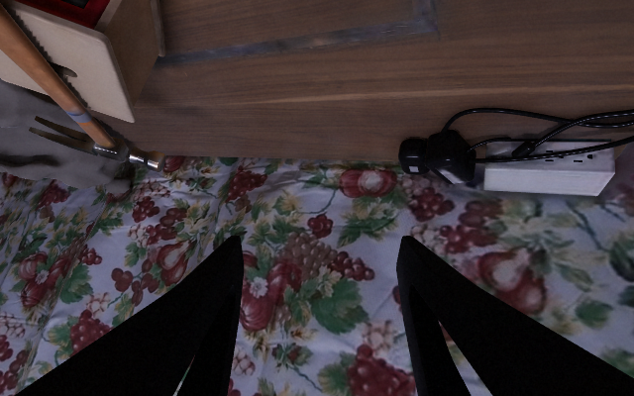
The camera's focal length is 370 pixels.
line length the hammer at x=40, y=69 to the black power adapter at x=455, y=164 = 46.9 cm
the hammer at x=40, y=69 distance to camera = 34.3 cm
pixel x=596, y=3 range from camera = 29.9 cm
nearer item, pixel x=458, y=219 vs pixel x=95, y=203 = Pixel x=458, y=219
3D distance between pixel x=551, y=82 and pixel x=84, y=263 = 86.5 cm
